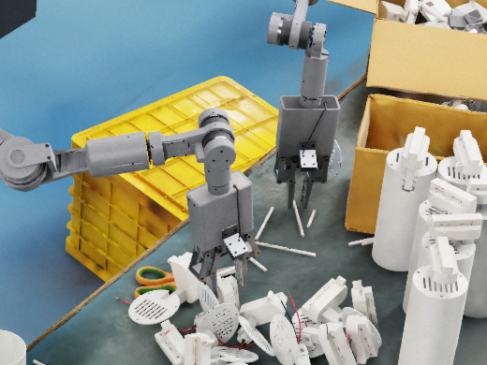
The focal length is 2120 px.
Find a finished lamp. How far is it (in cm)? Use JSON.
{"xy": [436, 308], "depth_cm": 318.5}
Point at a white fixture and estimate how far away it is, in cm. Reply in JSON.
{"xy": [170, 302], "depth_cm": 338.3}
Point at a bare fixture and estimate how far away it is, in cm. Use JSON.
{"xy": [208, 322], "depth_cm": 330.3}
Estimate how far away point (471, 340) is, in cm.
341.1
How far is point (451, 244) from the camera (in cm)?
328.7
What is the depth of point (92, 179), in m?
4.73
